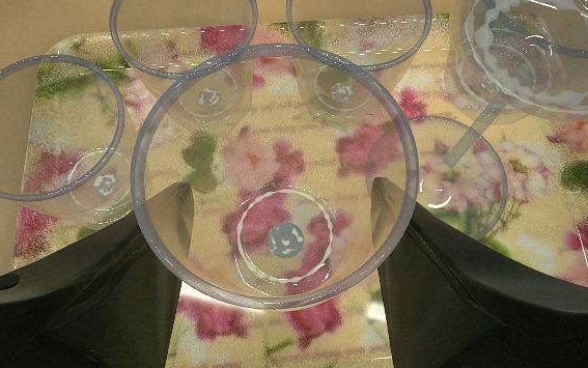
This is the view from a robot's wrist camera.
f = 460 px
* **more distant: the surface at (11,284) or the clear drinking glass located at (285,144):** the clear drinking glass located at (285,144)
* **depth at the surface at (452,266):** 81 mm
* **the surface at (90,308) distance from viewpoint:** 74 mm
